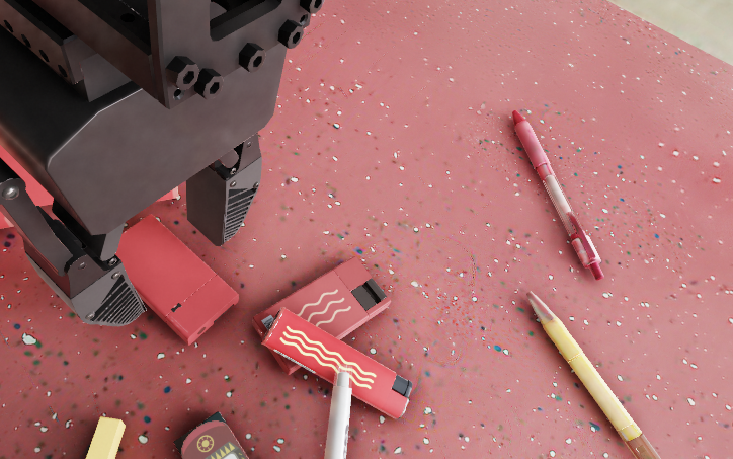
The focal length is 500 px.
Comparing how far the flat red box @ 155,257 and the surface at 501,42 are from the camera, the farther is the surface at 501,42.
The slim red lighter @ 292,346 appears at a camera distance of 0.242 meters.
The camera depth at the yellow pen @ 600,389 is 0.286 meters.
Along the camera's viewing axis, the red pen @ 547,177 is 0.366 meters out.
The camera depth at the surface at 14,93 is 0.114 meters.
From the camera, the surface at 607,103 is more distant than the surface at 568,303 by 0.116 meters.
Between the surface at 123,397 and the surface at 685,333, the one lying at greater depth is the surface at 685,333.
